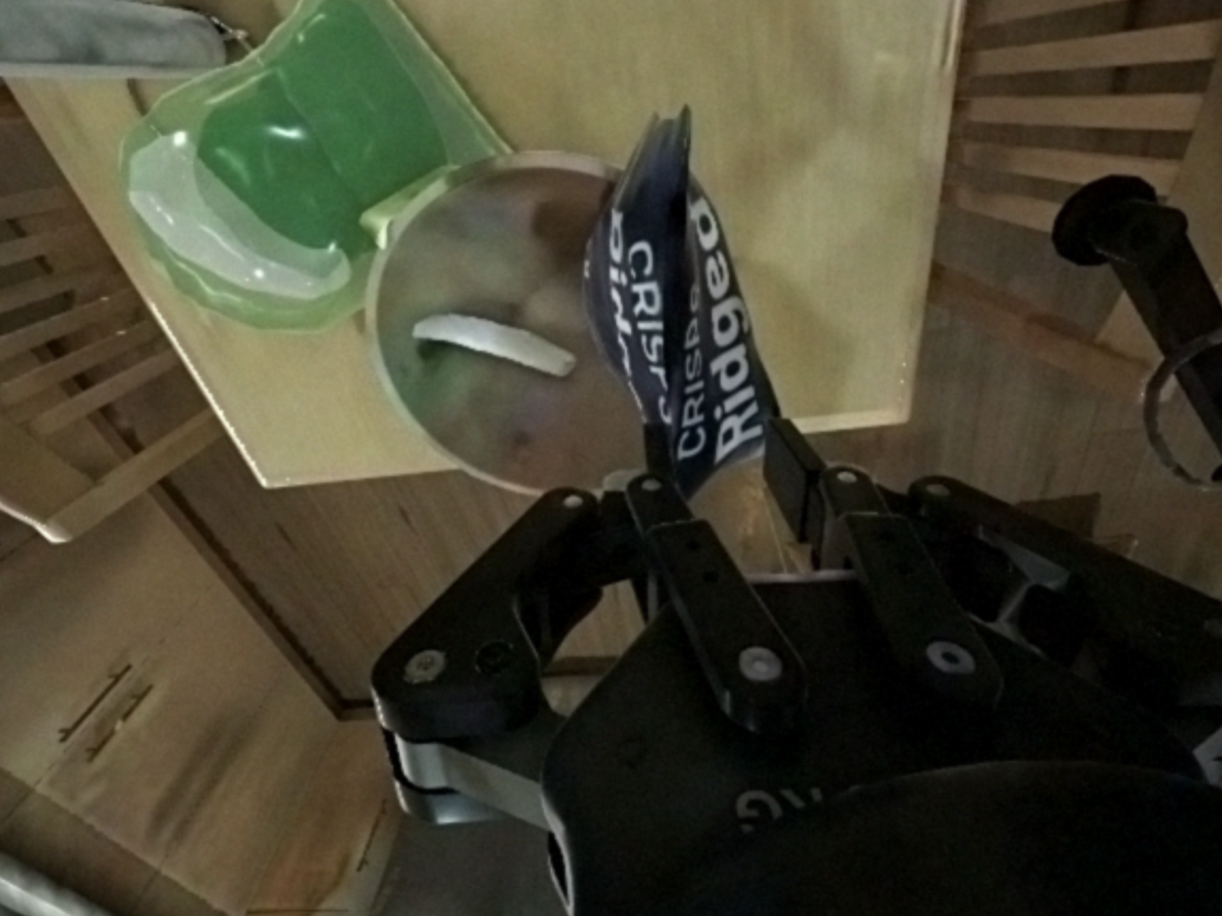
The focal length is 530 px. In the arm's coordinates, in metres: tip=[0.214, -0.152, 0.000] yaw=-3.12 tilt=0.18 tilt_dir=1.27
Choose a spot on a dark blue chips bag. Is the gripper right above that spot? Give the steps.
Dark blue chips bag: at (666, 338)
Where the gripper would land: (695, 346)
Offset right in the picture ≈ -0.014 m
Offset up in the picture ≈ 0.013 m
Picture right, in the arm's axes = (cos(yaw), sin(yaw)) = (cos(-3.12), sin(-3.12)) = (-1.000, -0.022)
Picture up, in the arm's axes = (-sin(yaw), cos(yaw)) = (0.022, -1.000)
Move = offset right × picture right + offset up × picture up = -0.014 × (-1.000, -0.022) + 0.013 × (0.022, -1.000) = (0.014, -0.013) m
New position = tip + move = (0.214, -0.152) + (0.014, -0.013) = (0.228, -0.165) m
Length of the move = √(0.014² + (-0.013)²) = 0.019 m
Lined up (within 0.02 m)? 0.019 < 0.02, so yes
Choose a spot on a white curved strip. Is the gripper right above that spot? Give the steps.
White curved strip: at (472, 332)
Where the gripper would land: (695, 346)
Offset right in the picture ≈ -0.176 m
Offset up in the picture ≈ -0.083 m (as if seen from straight overhead; perspective puts the point's pixel above the landing spot)
Picture right, in the arm's axes = (cos(yaw), sin(yaw)) = (cos(-3.12), sin(-3.12)) = (-1.000, -0.022)
Picture up, in the arm's axes = (-sin(yaw), cos(yaw)) = (0.022, -1.000)
Move = offset right × picture right + offset up × picture up = -0.176 × (-1.000, -0.022) + (-0.083) × (0.022, -1.000) = (0.174, 0.087) m
New position = tip + move = (0.214, -0.152) + (0.174, 0.087) = (0.388, -0.065) m
Length of the move = √(0.174² + 0.087²) = 0.195 m
Lined up (within 0.02 m)? 0.195 ≥ 0.02, so no
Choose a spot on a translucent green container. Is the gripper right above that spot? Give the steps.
Translucent green container: at (290, 177)
Where the gripper would land: (695, 346)
Offset right in the picture ≈ -0.242 m
Offset up in the picture ≈ 0.058 m
Picture right, in the arm's axes = (cos(yaw), sin(yaw)) = (cos(-3.12), sin(-3.12)) = (-1.000, -0.022)
Picture up, in the arm's axes = (-sin(yaw), cos(yaw)) = (0.022, -1.000)
Move = offset right × picture right + offset up × picture up = -0.242 × (-1.000, -0.022) + 0.058 × (0.022, -1.000) = (0.243, -0.053) m
New position = tip + move = (0.214, -0.152) + (0.243, -0.053) = (0.457, -0.205) m
Length of the move = √(0.243² + (-0.053)²) = 0.249 m
Lined up (within 0.02 m)? 0.249 ≥ 0.02, so no
